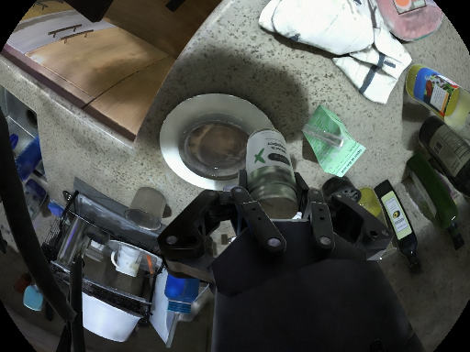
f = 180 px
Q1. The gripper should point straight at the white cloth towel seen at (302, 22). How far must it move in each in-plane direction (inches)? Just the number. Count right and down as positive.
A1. (2.0, -7.2)

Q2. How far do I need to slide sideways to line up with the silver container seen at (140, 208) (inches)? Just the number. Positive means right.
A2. -10.1

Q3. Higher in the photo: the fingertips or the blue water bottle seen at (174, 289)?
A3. the fingertips

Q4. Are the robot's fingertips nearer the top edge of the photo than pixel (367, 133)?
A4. no

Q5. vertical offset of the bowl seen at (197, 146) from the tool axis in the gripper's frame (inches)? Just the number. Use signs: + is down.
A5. 0.6

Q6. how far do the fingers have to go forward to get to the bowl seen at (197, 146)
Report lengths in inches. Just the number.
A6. 6.8

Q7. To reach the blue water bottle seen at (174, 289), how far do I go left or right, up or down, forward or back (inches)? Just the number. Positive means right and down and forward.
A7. (-7.1, 13.2, 2.4)

